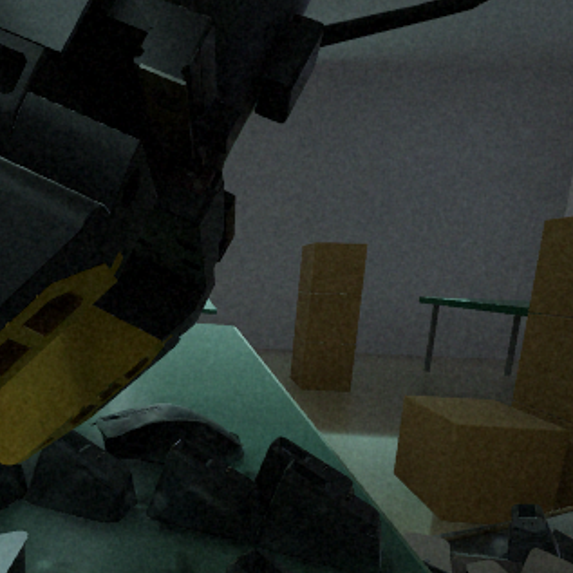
Point <373, 17> is how far from the camera?
Answer: 158mm
Point <234, 73> is how far from the camera?
Answer: 132mm
Point <140, 463> is how far from the camera?
Answer: 399mm
Point <188, 281> is how far from the camera?
Answer: 170mm
Point <228, 389> is how far from the camera?
Answer: 722mm
Point <116, 564> is how far from the camera?
Answer: 249mm
depth of point <158, 400>
Answer: 614mm
distance from point <234, 73> to point <228, 389>?
Answer: 621mm
